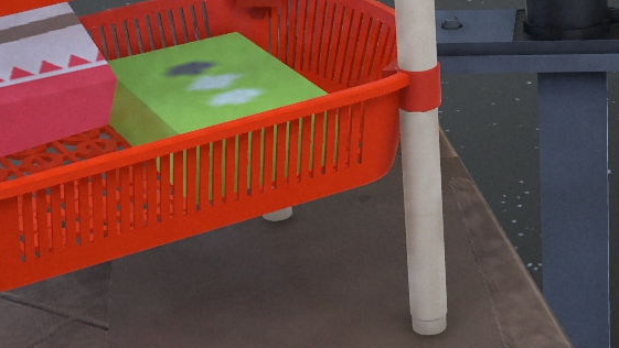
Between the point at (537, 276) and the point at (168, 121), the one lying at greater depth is the point at (537, 276).
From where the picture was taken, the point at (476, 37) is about 150 cm away.
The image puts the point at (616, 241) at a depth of 265 cm.
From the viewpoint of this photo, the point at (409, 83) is 105 cm away.
